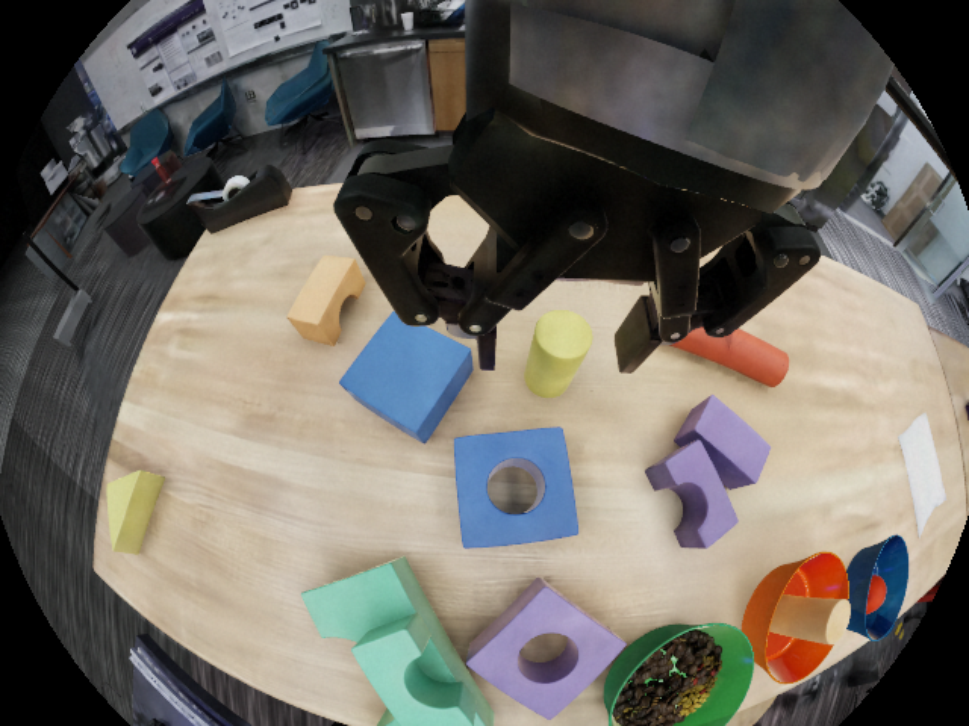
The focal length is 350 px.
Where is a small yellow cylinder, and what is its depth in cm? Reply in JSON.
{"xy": [547, 366], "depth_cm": 23.1}
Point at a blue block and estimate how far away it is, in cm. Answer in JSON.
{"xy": [473, 466], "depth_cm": 22.1}
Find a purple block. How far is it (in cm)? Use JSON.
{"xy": [577, 657], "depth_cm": 16.4}
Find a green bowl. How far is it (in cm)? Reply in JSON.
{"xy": [725, 636], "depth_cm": 15.9}
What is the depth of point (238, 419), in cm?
27.3
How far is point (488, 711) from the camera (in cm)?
16.1
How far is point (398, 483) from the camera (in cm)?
25.3
